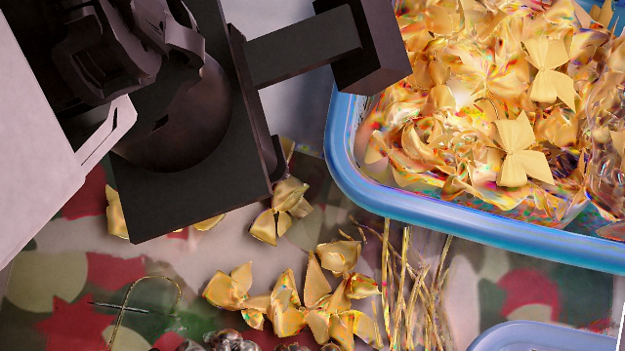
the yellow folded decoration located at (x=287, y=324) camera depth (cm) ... 87.7
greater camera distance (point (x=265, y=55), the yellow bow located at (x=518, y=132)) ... yellow bow located at (x=518, y=132)
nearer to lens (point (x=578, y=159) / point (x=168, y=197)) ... point (x=168, y=197)
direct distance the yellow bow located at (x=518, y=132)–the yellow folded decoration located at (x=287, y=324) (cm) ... 15.9
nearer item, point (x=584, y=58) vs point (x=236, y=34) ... point (x=236, y=34)
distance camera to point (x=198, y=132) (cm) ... 68.6
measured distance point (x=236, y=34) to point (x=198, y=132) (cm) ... 7.3
